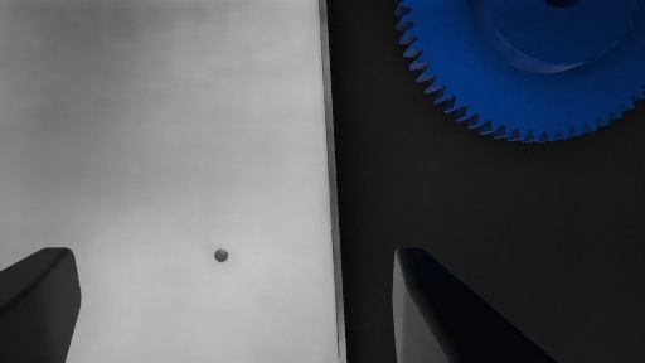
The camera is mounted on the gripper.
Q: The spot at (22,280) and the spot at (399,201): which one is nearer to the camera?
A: spot at (22,280)
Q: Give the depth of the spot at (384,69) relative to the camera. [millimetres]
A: 166
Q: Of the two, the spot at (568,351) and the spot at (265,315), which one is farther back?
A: spot at (568,351)
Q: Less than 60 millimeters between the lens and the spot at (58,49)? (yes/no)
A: No
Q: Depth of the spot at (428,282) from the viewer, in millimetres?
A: 96
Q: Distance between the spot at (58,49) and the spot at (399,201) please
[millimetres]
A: 80
